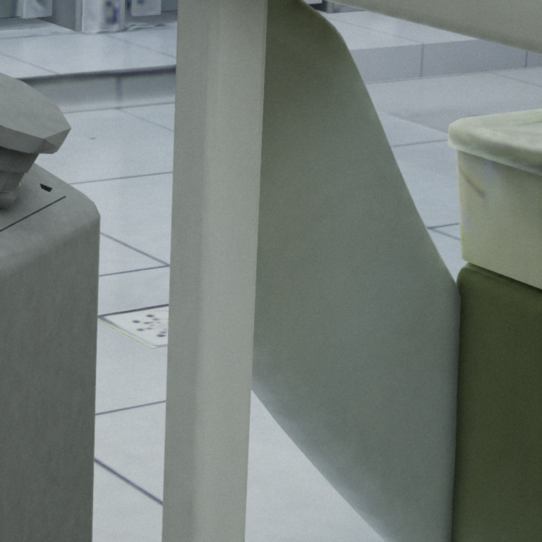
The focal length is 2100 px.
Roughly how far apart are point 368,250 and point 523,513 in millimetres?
186

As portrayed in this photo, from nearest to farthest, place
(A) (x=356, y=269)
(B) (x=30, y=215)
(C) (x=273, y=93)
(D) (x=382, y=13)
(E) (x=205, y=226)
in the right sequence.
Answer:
(B) (x=30, y=215) < (D) (x=382, y=13) < (E) (x=205, y=226) < (C) (x=273, y=93) < (A) (x=356, y=269)

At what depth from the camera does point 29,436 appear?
0.609 meters

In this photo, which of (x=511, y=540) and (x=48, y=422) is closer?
(x=48, y=422)

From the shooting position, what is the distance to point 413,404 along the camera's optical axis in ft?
4.200

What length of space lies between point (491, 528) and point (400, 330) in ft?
0.447

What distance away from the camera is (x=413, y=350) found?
1273 millimetres

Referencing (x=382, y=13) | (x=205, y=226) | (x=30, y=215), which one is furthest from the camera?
(x=205, y=226)

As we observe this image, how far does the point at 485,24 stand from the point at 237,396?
27.8 centimetres

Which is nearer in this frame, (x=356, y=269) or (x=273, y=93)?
(x=273, y=93)

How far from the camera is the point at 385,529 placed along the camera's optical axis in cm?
129.9

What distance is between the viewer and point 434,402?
1.289m

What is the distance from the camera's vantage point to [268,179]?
1.166 meters

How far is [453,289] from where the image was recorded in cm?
127.7

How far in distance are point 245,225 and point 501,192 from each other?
352 millimetres

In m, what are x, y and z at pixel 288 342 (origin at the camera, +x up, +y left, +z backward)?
(-0.041, -0.010, -1.210)

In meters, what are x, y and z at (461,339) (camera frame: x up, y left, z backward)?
(-0.042, -0.117, -1.287)

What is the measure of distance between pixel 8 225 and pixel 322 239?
618mm

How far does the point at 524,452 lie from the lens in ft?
4.107

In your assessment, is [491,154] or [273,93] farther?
[491,154]

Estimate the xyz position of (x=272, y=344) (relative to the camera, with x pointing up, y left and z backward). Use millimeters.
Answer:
(-42, -1, -1201)

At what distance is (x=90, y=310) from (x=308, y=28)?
541mm

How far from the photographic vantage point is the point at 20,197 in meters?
0.615
